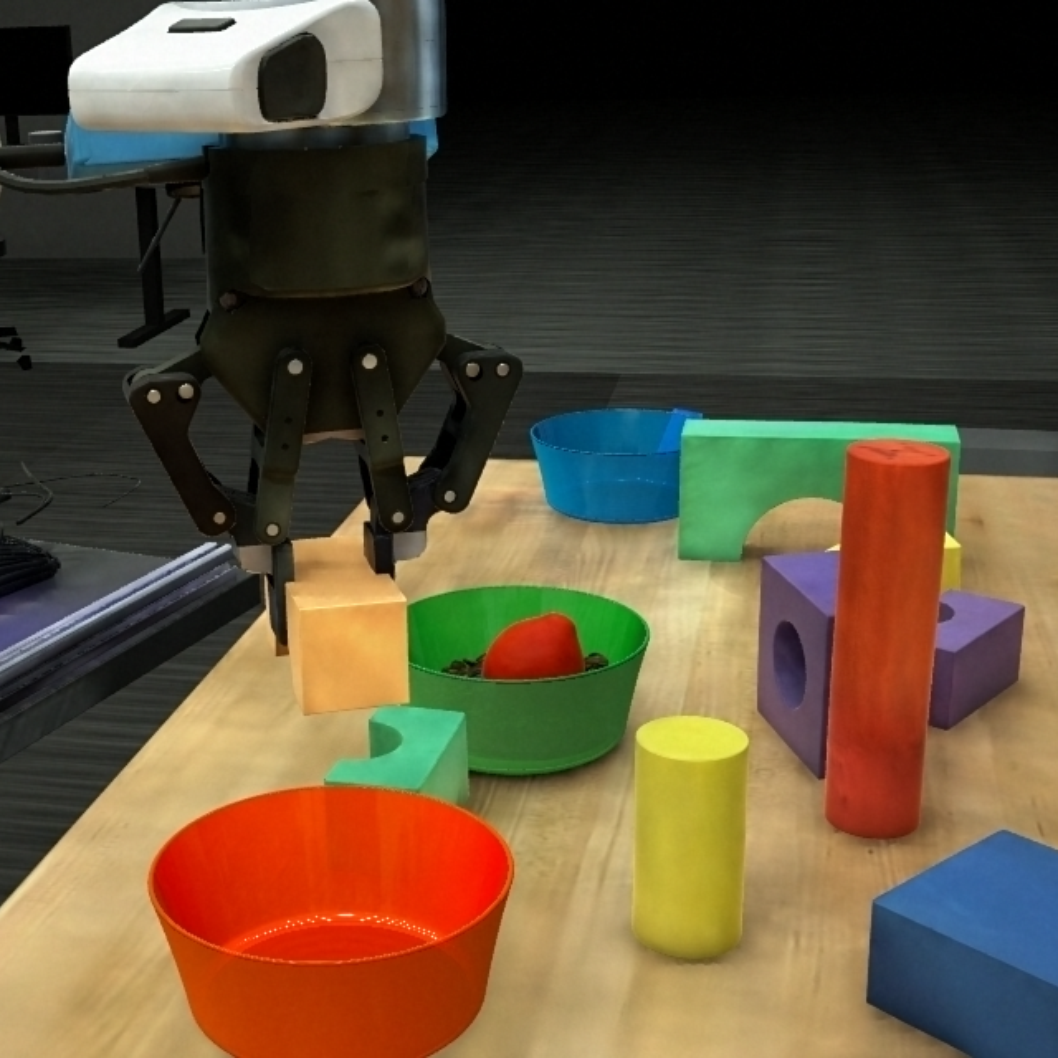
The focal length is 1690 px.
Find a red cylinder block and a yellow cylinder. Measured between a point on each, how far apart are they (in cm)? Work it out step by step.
Red cylinder block: at (865, 640), depth ≈ 63.8 cm
Yellow cylinder: at (673, 923), depth ≈ 58.2 cm
Offset in the image plane ≈ 12.5 cm
Depth offset = 63.8 - 58.2 = 5.6 cm
Distance = √(offset in the image plane² + depth offset²) = √(12.5² + 5.6²) = 13.7 cm
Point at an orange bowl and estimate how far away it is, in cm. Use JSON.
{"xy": [293, 956], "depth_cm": 58.9}
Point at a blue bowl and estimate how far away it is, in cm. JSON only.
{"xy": [612, 465], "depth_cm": 103.9}
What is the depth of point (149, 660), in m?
1.215
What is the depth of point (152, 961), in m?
0.597
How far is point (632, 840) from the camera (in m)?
0.668
